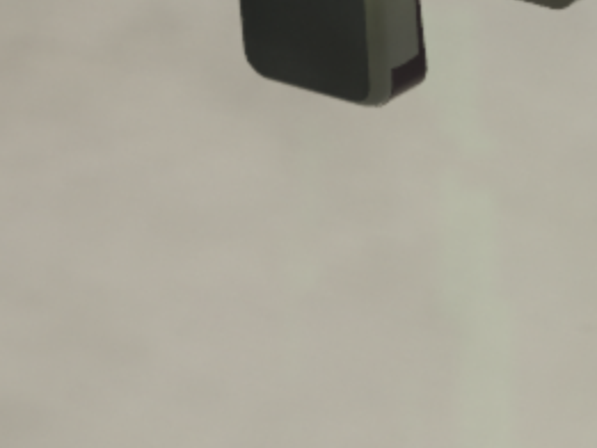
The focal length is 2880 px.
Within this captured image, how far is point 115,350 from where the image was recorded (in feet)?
1.209

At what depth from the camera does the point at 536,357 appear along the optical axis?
357 mm

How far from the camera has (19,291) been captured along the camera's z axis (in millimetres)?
384

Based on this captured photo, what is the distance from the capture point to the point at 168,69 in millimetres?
439

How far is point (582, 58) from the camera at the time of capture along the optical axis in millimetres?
429

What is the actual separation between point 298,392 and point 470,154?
64 millimetres

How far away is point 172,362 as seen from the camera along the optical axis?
36.5cm

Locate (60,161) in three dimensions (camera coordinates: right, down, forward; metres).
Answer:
(-0.034, -0.009, 0.416)

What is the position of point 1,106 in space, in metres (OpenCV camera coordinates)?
(-0.045, -0.018, 0.434)

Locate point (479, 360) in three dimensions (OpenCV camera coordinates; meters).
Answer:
(0.022, 0.017, 0.358)

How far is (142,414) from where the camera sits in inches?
13.96

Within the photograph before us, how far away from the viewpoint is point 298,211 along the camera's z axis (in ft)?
1.299

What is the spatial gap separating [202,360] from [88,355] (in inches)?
0.60

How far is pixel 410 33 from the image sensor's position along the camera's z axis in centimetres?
30.5
